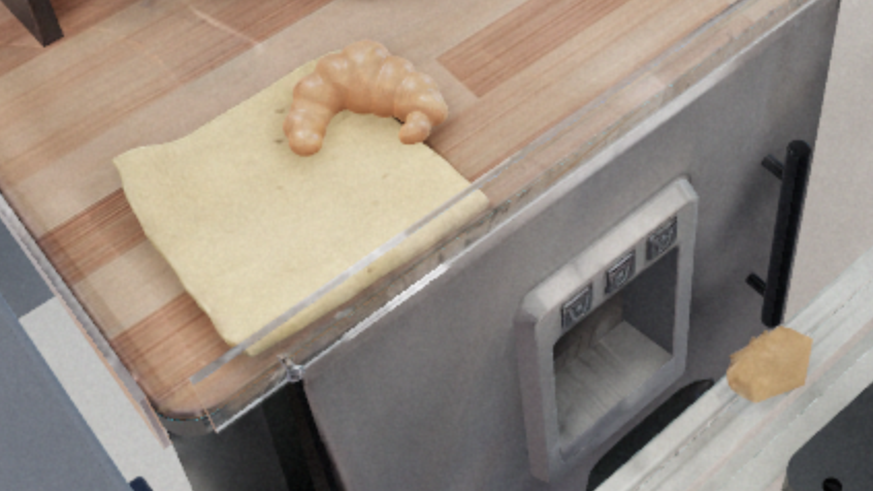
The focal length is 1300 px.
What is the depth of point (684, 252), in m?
0.68
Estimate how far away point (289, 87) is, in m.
0.53
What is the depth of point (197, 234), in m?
0.49
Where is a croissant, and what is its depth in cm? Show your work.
Location: (384, 75)
Edge pixels: (291, 103), (437, 86)
Apparent size = √((437 - 291)² + (103 - 86)²) = 147 px
Real size ≈ 5.8 cm
Distance = focal length · real size / apparent size = 1300 · 5.8 / 147 = 51.3 cm
